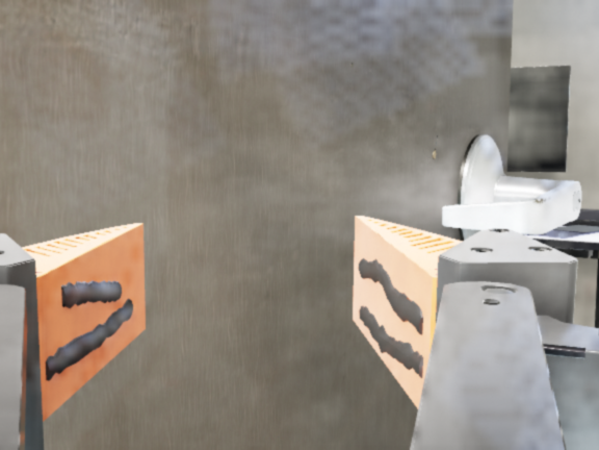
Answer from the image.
What direction, left or right, puts the gripper in line with the spot at (448, 7)? Answer: right
Could you estimate how far the spot at (456, 74) is from the fingertips of the gripper (centimeters)? Answer: about 39.6 cm
How far ahead of your fingertips is the spot at (448, 7), counting only the way the gripper faces (centimeters)? Answer: about 35.4 cm
You're looking through the wrist camera. How would you move to aim straight at the spot at (385, 22) (centimeters)? Answer: right 7.8 cm, up 7.7 cm
vertical offset, wrist-cam image, gripper line to the spot at (448, 7)
Give it in centimeters. Answer: up 9.3 cm
What's the remaining forward stroke to the spot at (385, 22) (centimeters)? Answer: about 27.0 cm
